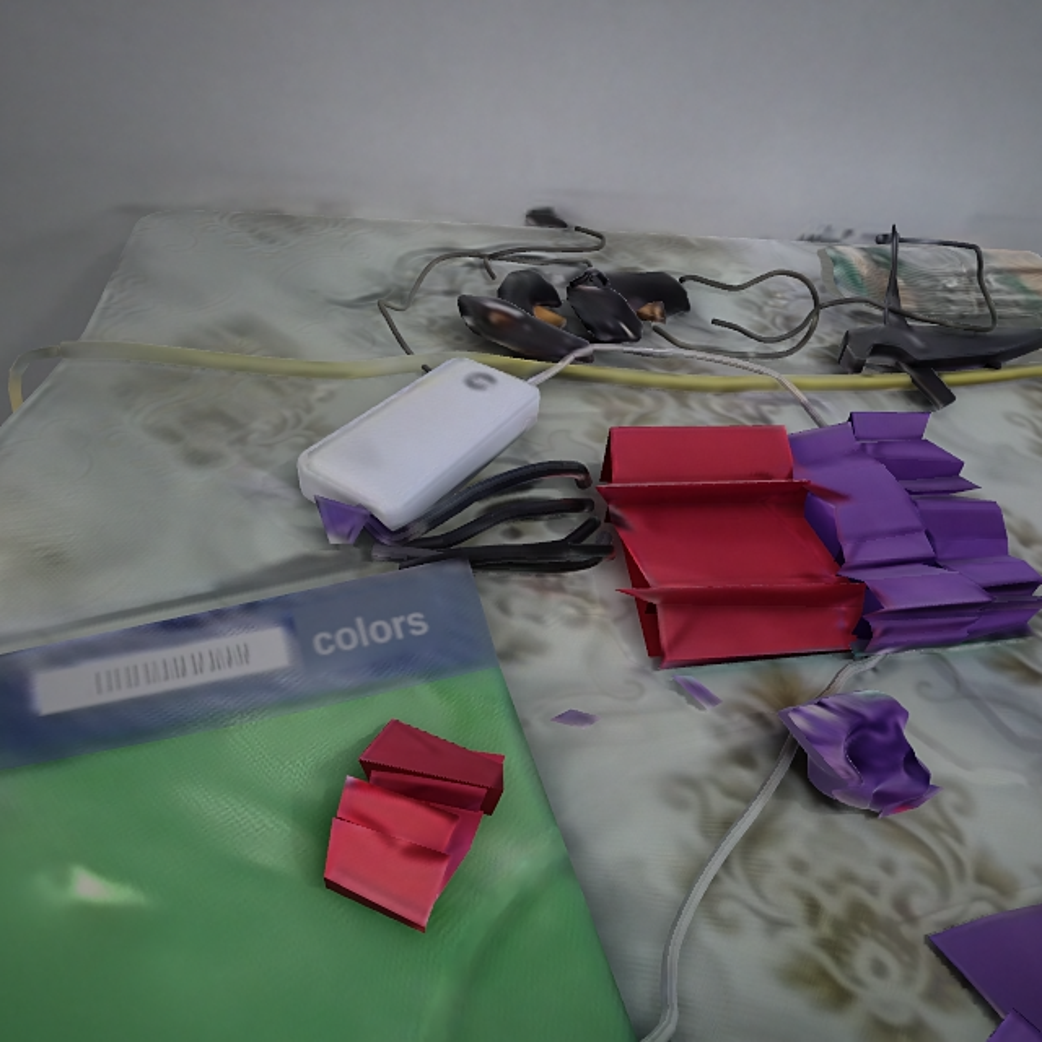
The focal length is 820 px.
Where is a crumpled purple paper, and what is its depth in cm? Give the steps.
Position in the image: (870, 743)
Endpoints: (834, 693), (889, 815)
Span in the image = sqrt((889 - 834)**2 + (815 - 693)**2) = 134 px
Real span ~ 5.7 cm
Distance from the camera = focal length * real span / span in the image = 820 * 5.7 / 134 = 34.9 cm
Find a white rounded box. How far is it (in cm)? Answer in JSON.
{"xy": [489, 404], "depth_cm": 51.7}
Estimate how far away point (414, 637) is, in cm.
39.4
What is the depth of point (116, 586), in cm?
42.7
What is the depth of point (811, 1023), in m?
0.30
